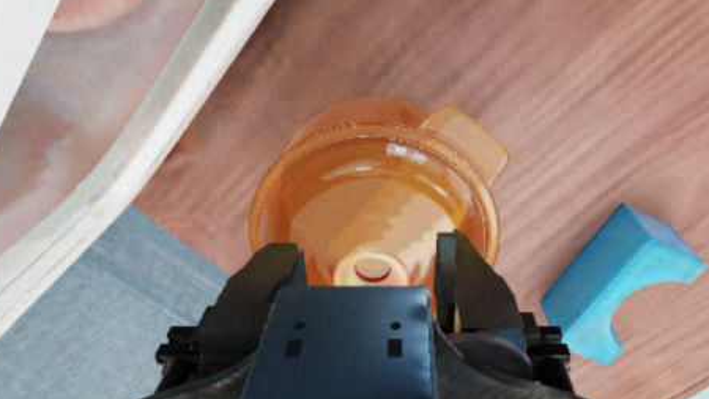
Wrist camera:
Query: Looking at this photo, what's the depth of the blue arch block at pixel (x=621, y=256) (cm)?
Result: Roughly 18.8 centimetres from the viewpoint.
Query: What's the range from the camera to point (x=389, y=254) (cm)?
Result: 15.2 centimetres.
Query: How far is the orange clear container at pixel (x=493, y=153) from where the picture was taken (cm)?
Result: 15.9 centimetres or so.
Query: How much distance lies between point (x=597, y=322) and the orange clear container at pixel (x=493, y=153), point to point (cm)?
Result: Approximately 9.5 centimetres.
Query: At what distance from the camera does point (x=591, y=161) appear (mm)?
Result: The depth is 197 millimetres.
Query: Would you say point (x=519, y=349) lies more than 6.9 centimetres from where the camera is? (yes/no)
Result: yes
